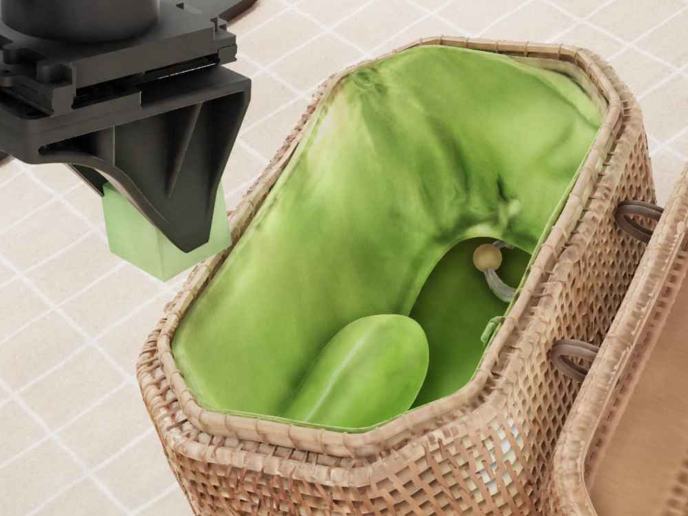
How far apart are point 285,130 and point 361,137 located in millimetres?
178

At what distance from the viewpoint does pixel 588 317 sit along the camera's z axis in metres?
0.838

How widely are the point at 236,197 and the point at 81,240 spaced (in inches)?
3.45

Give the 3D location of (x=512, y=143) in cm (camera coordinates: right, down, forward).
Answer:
(7.8, -5.3, 94.2)

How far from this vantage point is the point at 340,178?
93.3 cm

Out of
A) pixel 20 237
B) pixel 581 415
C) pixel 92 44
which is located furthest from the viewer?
pixel 20 237

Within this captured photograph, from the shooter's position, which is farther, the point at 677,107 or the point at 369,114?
the point at 677,107

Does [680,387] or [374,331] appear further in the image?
[374,331]

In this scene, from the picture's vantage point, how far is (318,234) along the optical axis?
913 mm

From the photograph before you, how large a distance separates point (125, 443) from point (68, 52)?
1.025 feet

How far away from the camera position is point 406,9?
1184mm

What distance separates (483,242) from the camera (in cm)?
100.3

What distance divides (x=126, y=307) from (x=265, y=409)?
0.182 meters

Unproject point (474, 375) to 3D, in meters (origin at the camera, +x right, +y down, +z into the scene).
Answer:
(0.049, 0.045, 0.771)

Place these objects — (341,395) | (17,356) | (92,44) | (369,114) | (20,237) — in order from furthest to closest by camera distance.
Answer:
(20,237), (17,356), (369,114), (341,395), (92,44)

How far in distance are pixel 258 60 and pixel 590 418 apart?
46.8 centimetres

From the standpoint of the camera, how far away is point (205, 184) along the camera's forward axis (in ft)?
2.564

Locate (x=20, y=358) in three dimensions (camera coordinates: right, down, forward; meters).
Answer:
(-0.165, 0.051, 1.033)

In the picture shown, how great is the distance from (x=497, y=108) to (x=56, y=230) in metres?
0.288

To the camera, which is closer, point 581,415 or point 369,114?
point 581,415

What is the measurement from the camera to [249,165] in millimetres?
1107

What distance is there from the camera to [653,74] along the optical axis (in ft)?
3.554

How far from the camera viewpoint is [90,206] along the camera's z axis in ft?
3.649
